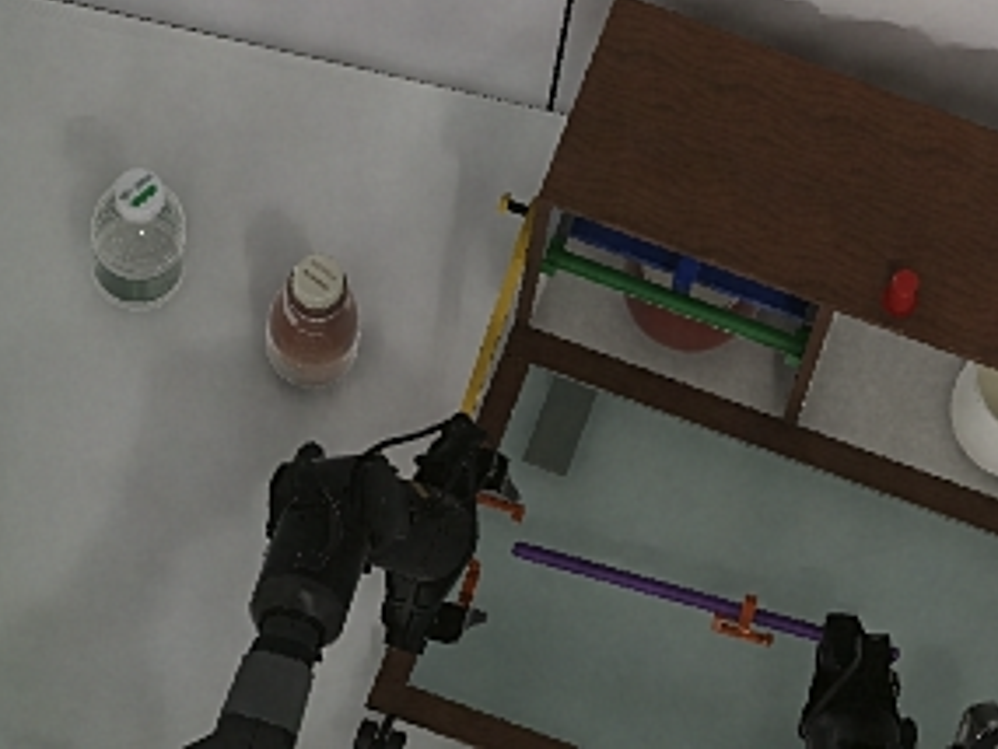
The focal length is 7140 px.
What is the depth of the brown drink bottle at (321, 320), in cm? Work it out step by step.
Physical size ≈ 5.8 cm
Edge pixels: (270, 320), (360, 320)
Size in the image = 360 − 270 = 90 px
Depth = focal length × physical size / size in the image = 7140 × 5.8 / 90 = 460.1 cm
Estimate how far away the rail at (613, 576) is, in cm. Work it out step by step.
Physical size ≈ 14.9 cm
Edge pixels: (514, 548), (742, 612)
Size in the image = √((742 − 514)² + (612 − 548)²) = 237 px
Depth = focal length × physical size / size in the image = 7140 × 14.9 / 237 = 448.9 cm
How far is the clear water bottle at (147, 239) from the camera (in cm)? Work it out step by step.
Physical size ≈ 6.0 cm
Edge pixels: (91, 239), (185, 239)
Size in the image = 185 − 91 = 94 px
Depth = focal length × physical size / size in the image = 7140 × 6.0 / 94 = 455.7 cm
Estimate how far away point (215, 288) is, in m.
4.677
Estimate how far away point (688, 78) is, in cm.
440.9
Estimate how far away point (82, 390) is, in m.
4.645
